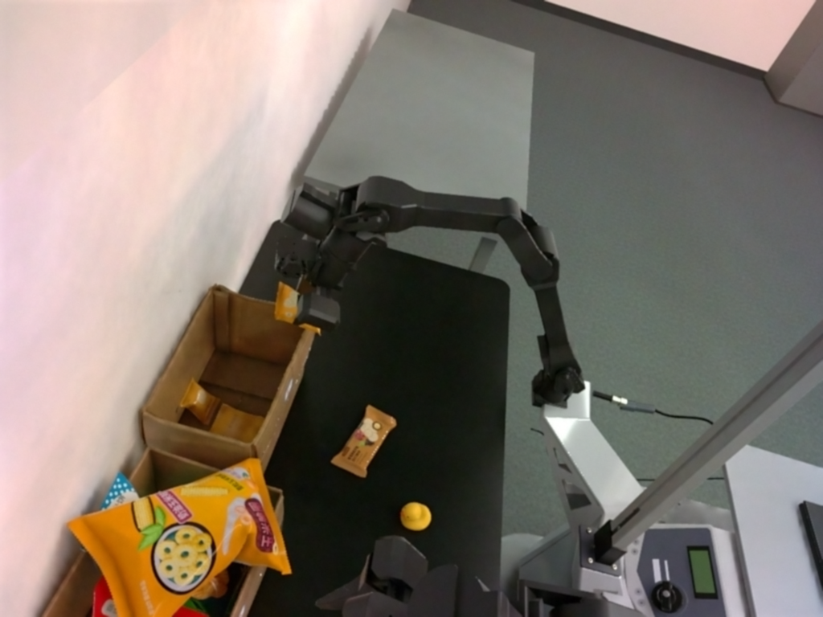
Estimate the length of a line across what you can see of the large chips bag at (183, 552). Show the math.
Physical size ≈ 12.7 cm
Endpoints: (162, 491), (196, 590)
Size in the image = √((196 - 162)² + (590 - 491)²) = 105 px
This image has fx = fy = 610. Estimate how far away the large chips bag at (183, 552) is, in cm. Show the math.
Distance from the camera = focal length · physical size / size in the image = 610 · 12.7 / 105 = 73.8 cm
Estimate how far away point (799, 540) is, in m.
1.008
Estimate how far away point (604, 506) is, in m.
1.119
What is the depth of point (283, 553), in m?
0.784
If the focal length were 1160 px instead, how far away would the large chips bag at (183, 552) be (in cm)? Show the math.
Distance from the camera = focal length · physical size / size in the image = 1160 · 12.7 / 105 = 140.3 cm
